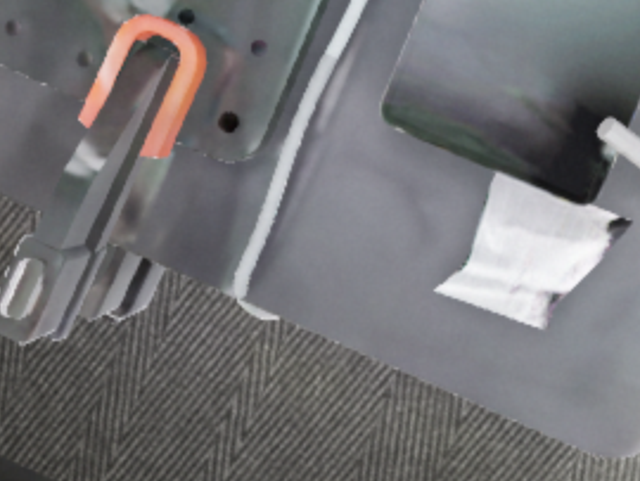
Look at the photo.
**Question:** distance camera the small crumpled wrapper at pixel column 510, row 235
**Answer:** 37.8 cm.

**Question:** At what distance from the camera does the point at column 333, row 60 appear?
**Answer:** 38.1 cm.

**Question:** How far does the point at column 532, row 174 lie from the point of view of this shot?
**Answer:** 35.5 cm.

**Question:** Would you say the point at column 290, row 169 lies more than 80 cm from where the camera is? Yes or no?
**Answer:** No.

